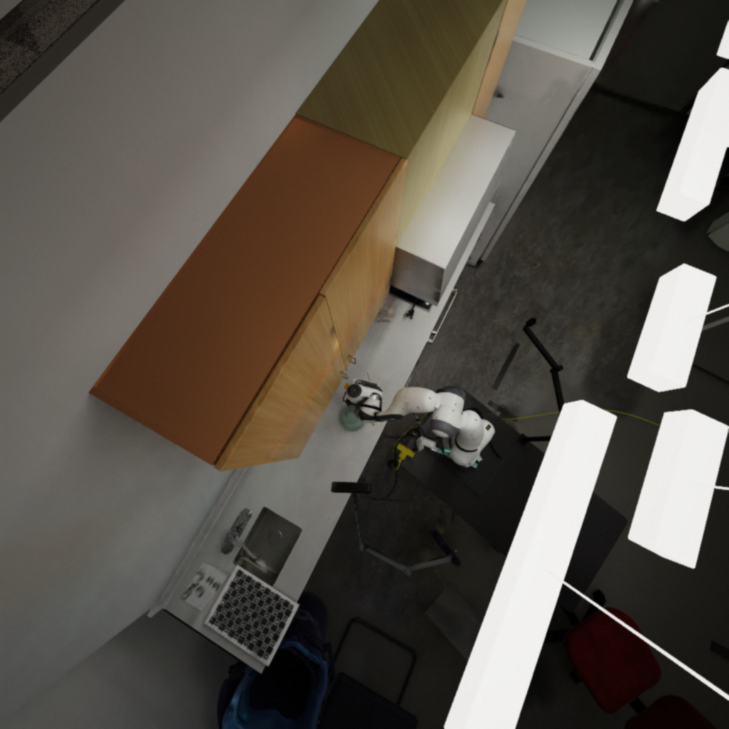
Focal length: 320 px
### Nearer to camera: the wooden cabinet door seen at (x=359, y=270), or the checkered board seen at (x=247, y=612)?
Looks like the wooden cabinet door.

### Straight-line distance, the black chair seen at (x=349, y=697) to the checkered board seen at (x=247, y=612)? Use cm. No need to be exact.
93 cm

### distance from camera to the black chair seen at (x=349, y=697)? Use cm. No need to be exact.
Looks like 193 cm.

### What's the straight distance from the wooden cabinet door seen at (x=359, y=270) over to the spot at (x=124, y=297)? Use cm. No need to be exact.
About 56 cm, straight-line.

